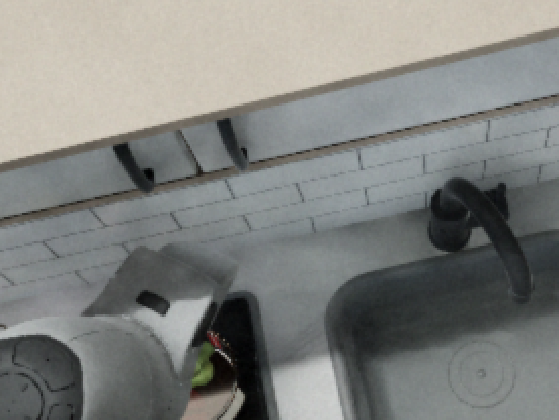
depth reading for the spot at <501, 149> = 80.1 cm
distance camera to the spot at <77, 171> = 57.1 cm
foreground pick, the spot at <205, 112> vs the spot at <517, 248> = the spot at <205, 112>
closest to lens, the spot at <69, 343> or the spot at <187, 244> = the spot at <69, 343>
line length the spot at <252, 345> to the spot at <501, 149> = 26.1 cm
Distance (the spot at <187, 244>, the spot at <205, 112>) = 28.3 cm
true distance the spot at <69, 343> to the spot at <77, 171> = 9.4 cm
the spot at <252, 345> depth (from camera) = 86.0 cm
